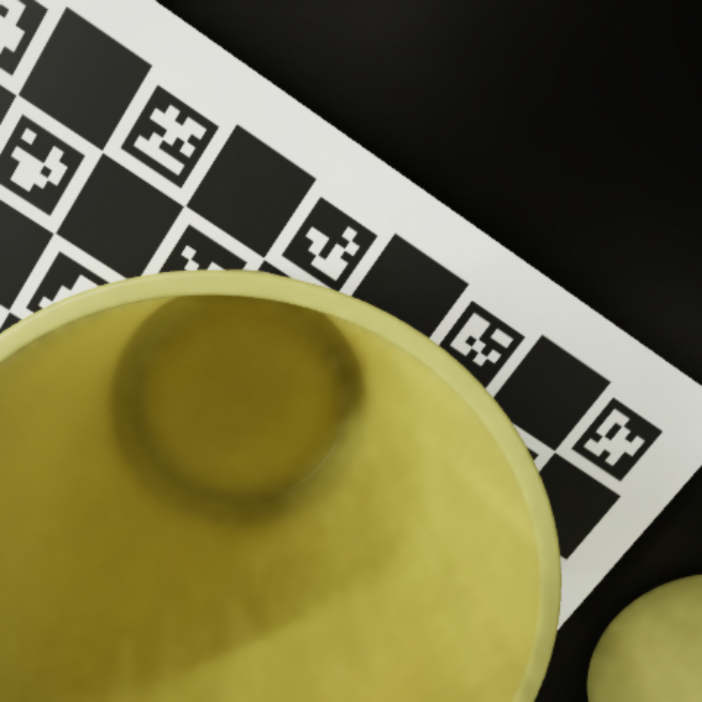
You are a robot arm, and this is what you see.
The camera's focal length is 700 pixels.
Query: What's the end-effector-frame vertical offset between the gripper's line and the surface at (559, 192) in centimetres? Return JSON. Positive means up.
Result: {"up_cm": 4.7}
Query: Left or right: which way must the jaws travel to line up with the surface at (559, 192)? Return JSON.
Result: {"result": "right"}
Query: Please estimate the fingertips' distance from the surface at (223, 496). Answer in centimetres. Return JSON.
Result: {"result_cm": 8.3}
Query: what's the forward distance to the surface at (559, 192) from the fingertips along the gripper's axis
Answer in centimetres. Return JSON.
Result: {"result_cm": 9.0}
